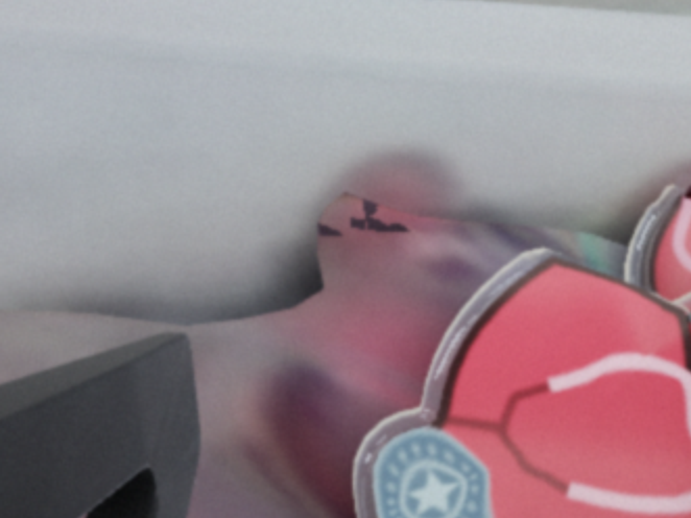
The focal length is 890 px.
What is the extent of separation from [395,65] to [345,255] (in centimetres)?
3.8

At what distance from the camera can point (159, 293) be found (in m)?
0.187

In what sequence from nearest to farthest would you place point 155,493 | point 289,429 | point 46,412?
point 46,412 → point 155,493 → point 289,429

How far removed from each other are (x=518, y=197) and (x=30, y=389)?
108mm

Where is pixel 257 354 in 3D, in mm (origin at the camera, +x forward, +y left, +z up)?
(162, 15, -17)

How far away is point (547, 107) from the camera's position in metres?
0.144

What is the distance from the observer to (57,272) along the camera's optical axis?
0.617ft

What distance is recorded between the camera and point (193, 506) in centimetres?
15.3

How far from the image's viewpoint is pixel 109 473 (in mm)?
72

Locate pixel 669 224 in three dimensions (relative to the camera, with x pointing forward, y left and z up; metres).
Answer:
(0.145, -0.054, 0.006)

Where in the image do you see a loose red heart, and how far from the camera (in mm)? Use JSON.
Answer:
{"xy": [554, 471], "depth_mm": 122}

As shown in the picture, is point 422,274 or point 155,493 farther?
point 422,274

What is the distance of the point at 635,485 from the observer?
0.120 meters

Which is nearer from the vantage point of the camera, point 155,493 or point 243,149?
point 155,493

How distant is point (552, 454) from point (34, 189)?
4.26 inches

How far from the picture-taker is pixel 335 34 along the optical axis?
0.147 m

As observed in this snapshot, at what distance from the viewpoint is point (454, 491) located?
12.2 cm

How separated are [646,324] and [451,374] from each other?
0.030m
